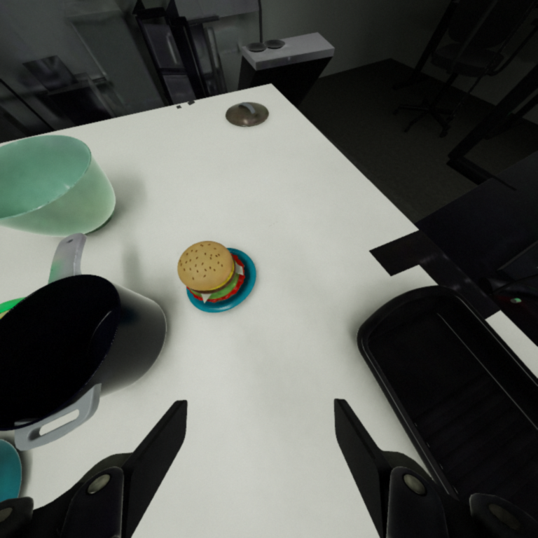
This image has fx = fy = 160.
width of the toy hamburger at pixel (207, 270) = 6.6 centimeters
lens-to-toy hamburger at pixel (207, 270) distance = 17.3 centimeters
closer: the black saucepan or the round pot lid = the black saucepan
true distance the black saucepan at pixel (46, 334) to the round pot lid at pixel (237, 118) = 53.5 centimeters
